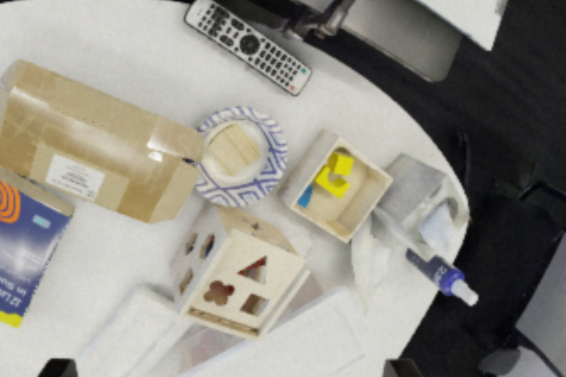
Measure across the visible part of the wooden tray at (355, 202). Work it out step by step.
Physical span ~ 13.2 cm
Edge pixels: (310, 221), (358, 152)
Span in the image = sqrt((358 - 310)**2 + (221 - 152)**2) = 84 px
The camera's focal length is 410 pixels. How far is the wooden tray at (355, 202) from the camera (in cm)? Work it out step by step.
Distance = focal length * physical span / span in the image = 410 * 13.2 / 84 = 64.4 cm
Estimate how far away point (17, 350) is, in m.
0.665
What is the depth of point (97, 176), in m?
0.542
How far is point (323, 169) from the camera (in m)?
0.642
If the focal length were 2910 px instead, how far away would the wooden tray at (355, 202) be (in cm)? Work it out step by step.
Distance = focal length * physical span / span in the image = 2910 * 13.2 / 84 = 457.3 cm
